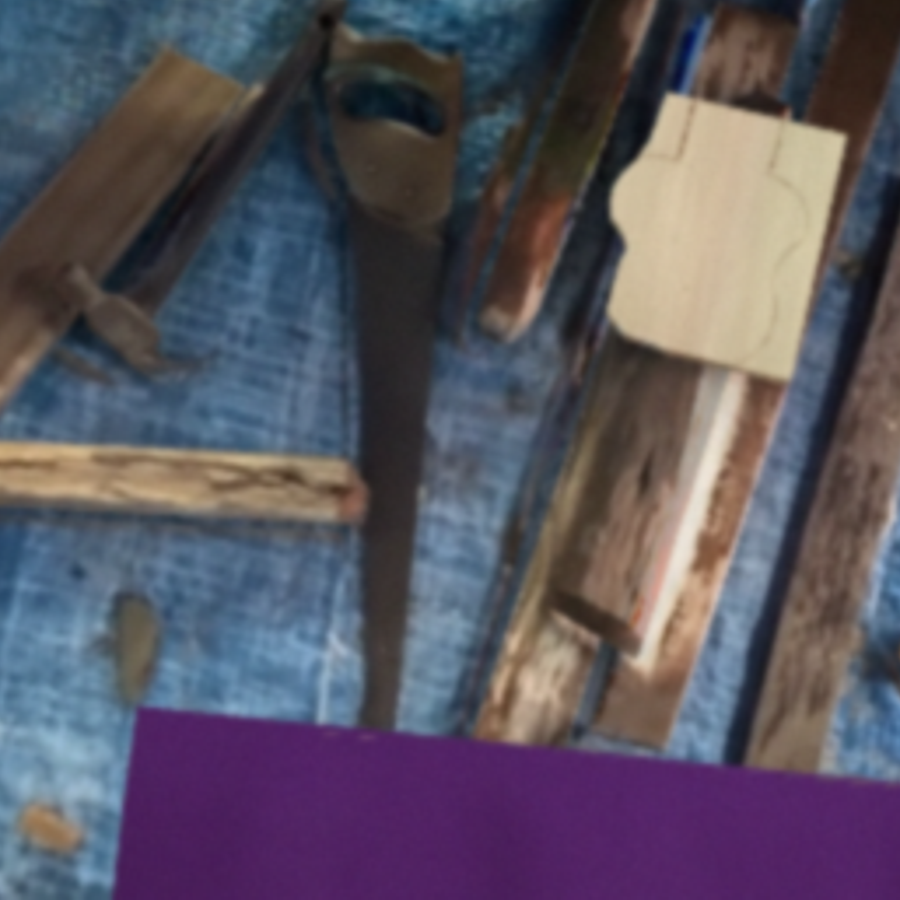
- What distance separates the weathered wooden stick seen at x=138, y=485 from the camera in m?
= 2.30
- What's the actual width across the weathered wooden plank seen at x=593, y=579 in m?
= 0.09
- How long is the weathered wooden plank seen at x=593, y=579 at its longest point in m?
= 0.19
